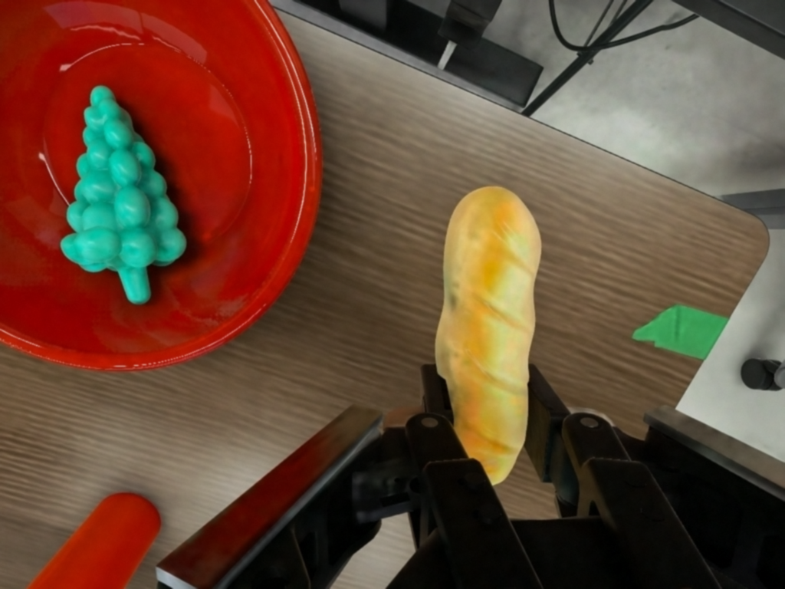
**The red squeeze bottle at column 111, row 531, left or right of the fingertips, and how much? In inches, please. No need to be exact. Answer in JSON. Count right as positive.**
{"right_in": -6}

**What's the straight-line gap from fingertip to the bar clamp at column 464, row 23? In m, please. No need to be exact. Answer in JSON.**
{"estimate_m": 0.19}

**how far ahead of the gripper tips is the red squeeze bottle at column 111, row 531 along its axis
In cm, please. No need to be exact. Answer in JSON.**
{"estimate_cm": 4}

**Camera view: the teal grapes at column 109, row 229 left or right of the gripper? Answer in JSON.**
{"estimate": "left"}

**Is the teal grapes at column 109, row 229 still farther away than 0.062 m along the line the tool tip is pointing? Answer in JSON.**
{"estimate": false}

